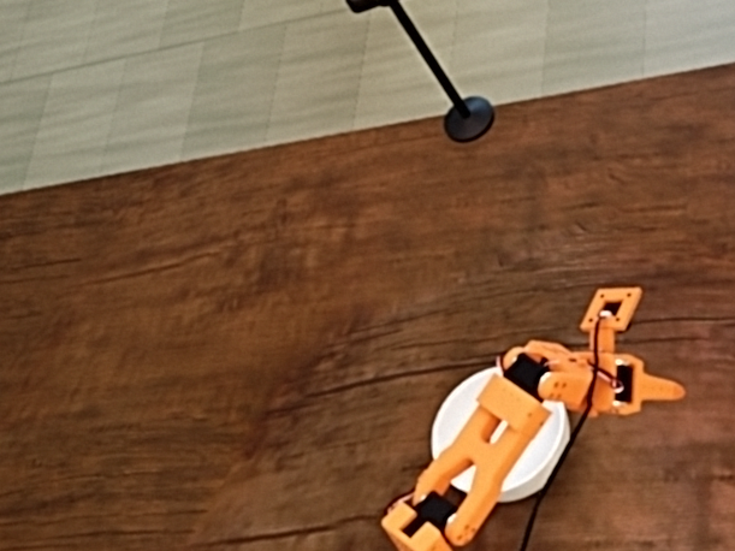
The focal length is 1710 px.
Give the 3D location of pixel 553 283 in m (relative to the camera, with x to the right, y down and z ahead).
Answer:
(0.191, 0.008, 1.746)

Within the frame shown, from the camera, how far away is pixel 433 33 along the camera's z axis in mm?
3106

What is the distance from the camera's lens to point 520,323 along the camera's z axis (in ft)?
5.70

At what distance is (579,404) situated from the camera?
1.38m

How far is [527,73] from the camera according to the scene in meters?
2.95

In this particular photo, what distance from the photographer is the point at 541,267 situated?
1.76 meters

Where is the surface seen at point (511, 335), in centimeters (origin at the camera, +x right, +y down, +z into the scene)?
(14.7, 6.1, 173.5)

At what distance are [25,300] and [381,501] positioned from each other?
601 mm

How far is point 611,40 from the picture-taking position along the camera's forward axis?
9.546 ft

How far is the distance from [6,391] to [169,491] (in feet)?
0.97

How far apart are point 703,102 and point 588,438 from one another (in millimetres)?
396

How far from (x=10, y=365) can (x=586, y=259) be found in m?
0.71

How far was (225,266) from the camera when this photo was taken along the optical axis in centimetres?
196.1

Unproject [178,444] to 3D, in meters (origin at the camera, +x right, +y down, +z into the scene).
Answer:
(-0.204, 0.183, 1.852)

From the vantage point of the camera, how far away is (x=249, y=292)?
6.311ft

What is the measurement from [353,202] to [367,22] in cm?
132.7

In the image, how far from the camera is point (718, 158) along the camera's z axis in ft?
5.70

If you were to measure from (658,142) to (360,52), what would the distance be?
144.1cm
